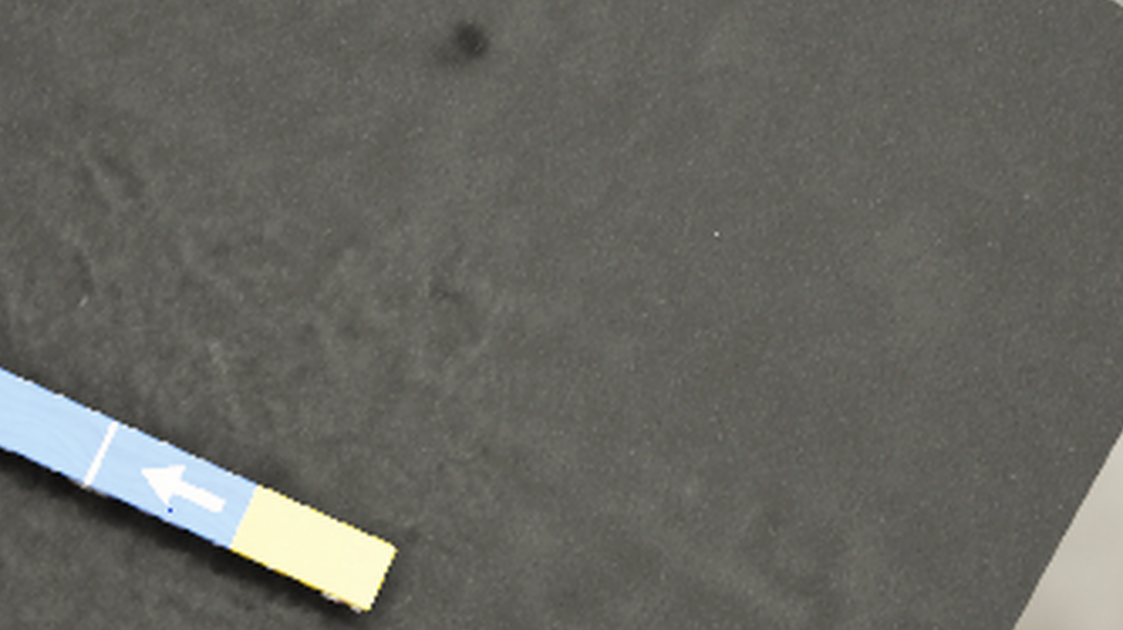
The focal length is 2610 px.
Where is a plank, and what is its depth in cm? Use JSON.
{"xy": [38, 426], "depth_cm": 97.0}
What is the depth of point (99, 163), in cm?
100.1
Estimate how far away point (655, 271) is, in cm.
102.1
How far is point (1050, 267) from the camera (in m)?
1.039
